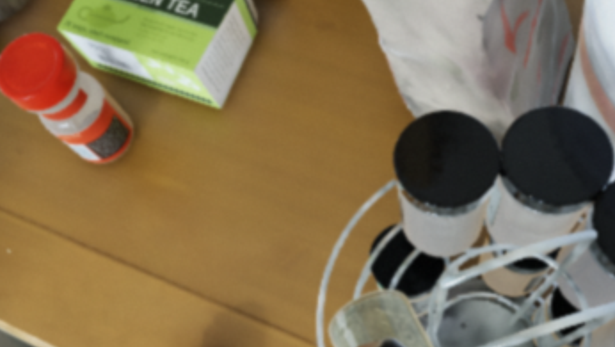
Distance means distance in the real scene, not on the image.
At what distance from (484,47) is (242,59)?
0.276m

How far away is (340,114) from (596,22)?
27.3 centimetres

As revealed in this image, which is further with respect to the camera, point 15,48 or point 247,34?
point 247,34

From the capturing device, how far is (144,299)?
53.7cm

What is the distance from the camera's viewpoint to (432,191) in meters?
0.288

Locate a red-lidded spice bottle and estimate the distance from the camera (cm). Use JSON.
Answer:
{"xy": [80, 109], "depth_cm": 50.9}

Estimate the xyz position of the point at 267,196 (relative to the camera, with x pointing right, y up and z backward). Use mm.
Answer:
(-32, -18, -550)

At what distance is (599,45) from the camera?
0.319m

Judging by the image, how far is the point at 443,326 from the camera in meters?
0.488

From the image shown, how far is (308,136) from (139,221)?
0.511 ft

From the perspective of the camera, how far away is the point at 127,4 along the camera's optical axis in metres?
0.551

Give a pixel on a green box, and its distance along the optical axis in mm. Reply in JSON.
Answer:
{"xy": [123, 0], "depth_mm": 553}

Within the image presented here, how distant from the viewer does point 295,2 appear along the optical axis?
1.988ft

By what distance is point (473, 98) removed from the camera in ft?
1.410

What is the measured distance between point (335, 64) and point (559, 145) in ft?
1.032

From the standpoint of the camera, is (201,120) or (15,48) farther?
(201,120)

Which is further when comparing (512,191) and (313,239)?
(313,239)

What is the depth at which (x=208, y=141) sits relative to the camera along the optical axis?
574 mm

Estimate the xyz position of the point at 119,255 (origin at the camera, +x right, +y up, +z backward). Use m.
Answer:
(-0.153, -0.066, -0.553)
